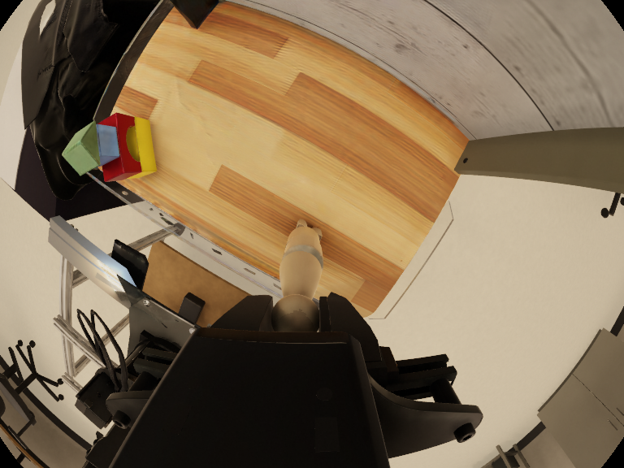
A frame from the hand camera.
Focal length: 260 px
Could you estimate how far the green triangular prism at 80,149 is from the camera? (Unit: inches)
5.3 in
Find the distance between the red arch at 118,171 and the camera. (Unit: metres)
0.182 m
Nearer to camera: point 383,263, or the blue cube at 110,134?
The blue cube at 110,134
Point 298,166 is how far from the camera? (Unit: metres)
0.242 m
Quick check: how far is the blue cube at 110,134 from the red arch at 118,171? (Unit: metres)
0.035 m
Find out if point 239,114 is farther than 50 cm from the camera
No
